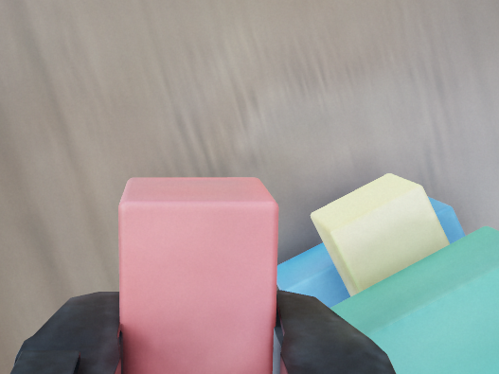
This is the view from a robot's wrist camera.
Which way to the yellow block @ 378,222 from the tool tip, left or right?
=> right
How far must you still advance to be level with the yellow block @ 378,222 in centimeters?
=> 5.8cm
